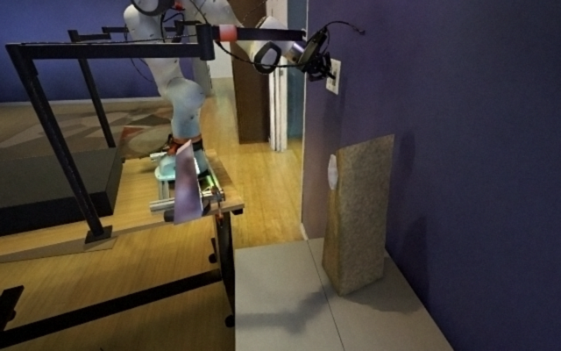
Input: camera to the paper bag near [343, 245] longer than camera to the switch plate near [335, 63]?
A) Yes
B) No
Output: B
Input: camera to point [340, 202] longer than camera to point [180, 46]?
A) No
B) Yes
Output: B
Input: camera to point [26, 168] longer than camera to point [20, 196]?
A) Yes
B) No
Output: A
